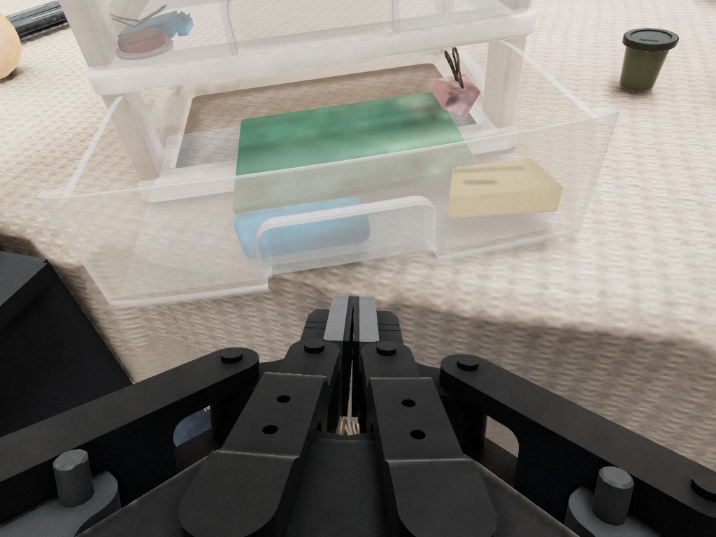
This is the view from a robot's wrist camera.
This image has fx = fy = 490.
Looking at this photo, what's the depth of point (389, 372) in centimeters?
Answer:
Around 10.7 cm
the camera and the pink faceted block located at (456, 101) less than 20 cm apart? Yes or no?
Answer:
No
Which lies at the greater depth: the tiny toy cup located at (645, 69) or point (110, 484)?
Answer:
The tiny toy cup located at (645, 69)
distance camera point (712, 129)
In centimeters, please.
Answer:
Around 27.5 cm
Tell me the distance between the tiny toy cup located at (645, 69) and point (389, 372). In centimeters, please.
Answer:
Around 29.5 cm
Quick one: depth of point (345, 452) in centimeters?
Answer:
Around 8.2 cm
